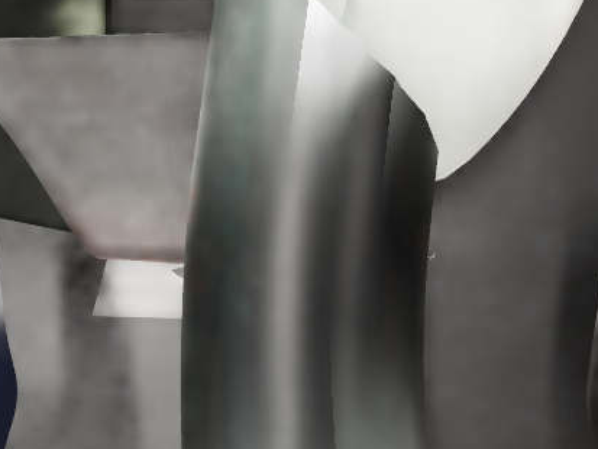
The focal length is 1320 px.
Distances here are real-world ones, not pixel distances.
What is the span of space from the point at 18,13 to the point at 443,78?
0.185 ft

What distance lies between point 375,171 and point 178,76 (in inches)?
1.29

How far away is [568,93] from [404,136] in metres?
0.043

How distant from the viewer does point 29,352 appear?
0.172 meters

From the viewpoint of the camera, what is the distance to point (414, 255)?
0.128m

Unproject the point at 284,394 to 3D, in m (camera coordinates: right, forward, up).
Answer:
(-0.001, 0.119, -0.015)

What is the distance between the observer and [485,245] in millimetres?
167

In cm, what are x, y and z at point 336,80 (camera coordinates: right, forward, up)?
(0.3, 12.2, 1.3)

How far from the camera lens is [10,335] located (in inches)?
6.73

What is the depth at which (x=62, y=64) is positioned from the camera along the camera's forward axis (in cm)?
14.5

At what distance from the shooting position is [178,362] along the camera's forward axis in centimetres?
17.2

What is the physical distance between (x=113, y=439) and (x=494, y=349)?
0.051m

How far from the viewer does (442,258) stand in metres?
0.168

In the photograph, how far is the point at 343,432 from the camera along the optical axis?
0.391 ft

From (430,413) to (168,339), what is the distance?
1.40 inches

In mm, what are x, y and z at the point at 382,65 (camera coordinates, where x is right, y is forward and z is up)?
(8, 124, 15)

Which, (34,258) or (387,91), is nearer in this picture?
(387,91)

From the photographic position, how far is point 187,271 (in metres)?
0.128
